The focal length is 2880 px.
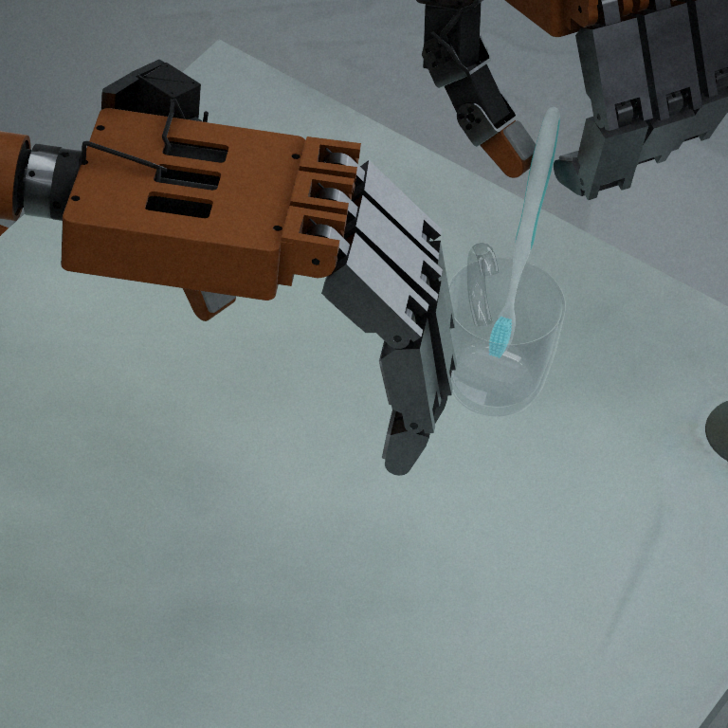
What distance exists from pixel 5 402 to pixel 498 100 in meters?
0.386

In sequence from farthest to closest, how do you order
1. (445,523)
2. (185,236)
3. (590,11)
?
(445,523), (590,11), (185,236)

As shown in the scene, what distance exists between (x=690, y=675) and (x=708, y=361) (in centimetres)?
26.7

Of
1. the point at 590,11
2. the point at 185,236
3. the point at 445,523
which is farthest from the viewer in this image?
the point at 445,523

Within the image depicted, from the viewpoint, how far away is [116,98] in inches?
66.70

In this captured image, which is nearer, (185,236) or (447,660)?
(185,236)

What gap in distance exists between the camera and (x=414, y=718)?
1780mm

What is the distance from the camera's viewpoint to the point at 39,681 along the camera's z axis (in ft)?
5.837

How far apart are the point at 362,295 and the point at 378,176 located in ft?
0.326

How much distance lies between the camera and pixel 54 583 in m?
1.829

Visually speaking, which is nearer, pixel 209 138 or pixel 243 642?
pixel 209 138

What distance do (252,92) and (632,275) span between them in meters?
0.321

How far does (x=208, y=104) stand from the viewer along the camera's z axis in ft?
6.973

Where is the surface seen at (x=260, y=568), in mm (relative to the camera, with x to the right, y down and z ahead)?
(-67, 131, 1848)

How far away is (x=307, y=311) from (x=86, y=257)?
395 mm

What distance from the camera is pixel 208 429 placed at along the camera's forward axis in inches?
75.62

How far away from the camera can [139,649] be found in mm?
1800

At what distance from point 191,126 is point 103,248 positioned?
0.377 feet

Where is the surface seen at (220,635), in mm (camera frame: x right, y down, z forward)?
(-90, 171, 1811)

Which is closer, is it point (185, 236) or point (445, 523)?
point (185, 236)

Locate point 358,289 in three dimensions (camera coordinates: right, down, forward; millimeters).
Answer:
(-3, -42, 1618)

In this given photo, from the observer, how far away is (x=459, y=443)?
192.8 cm

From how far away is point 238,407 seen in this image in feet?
6.350
